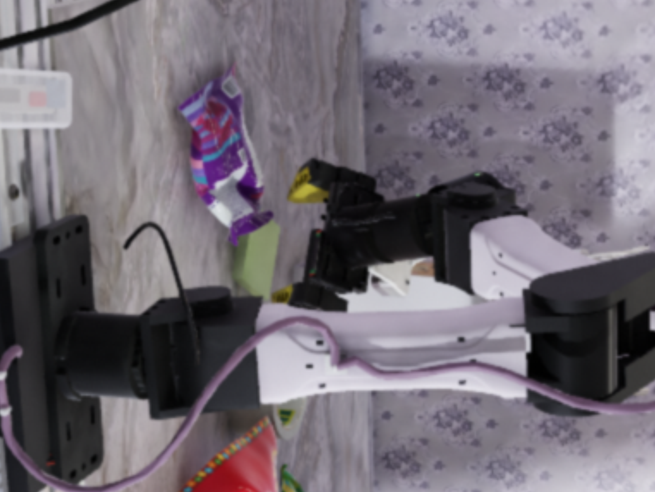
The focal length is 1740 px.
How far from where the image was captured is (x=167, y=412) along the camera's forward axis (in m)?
1.276

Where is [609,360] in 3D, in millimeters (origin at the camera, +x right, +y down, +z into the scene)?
(202, 82, 1248)

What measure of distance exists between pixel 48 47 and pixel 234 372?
28.2cm

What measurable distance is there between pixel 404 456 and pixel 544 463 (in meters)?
0.171

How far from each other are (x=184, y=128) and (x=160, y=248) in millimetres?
113

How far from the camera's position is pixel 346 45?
1.939 metres

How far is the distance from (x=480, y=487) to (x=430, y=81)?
48.8cm

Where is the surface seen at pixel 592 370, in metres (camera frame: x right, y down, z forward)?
(0.188, 0.089, 1.241)

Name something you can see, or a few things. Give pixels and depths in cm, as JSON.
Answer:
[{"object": "purple snack bag", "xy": [205, 110], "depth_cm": 152.4}]

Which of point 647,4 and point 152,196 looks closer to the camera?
point 152,196

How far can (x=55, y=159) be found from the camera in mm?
1321

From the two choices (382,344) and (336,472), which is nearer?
(382,344)

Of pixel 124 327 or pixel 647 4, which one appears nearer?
pixel 124 327

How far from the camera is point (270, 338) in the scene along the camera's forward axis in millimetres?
1252

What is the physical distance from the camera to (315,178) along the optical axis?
5.349 ft

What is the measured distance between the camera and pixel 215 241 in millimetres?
1617

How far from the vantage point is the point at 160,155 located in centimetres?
149.5

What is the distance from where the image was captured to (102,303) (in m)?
1.404
